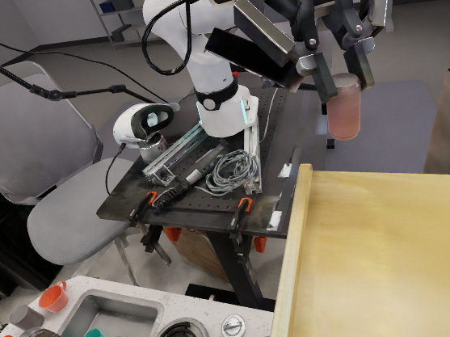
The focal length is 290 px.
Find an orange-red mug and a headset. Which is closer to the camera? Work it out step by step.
Orange-red mug: at (54, 295), depth ~ 76.7 cm
Headset: at (153, 120), depth ~ 93.8 cm
Comparison: 76.7 < 93.8
Answer: orange-red mug
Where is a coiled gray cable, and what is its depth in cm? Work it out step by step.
Position in the image: (215, 171)
Endpoints: (208, 187), (251, 156)
Size in pixels = sqrt((251 - 208)**2 + (187 - 156)**2) = 53 px
Actual size ~ 13.9 cm
Distance = focal length * actual size / size in pixels = 290 * 13.9 / 53 = 76.1 cm
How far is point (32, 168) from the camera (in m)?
1.280
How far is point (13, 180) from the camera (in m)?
1.220
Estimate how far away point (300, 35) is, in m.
0.237
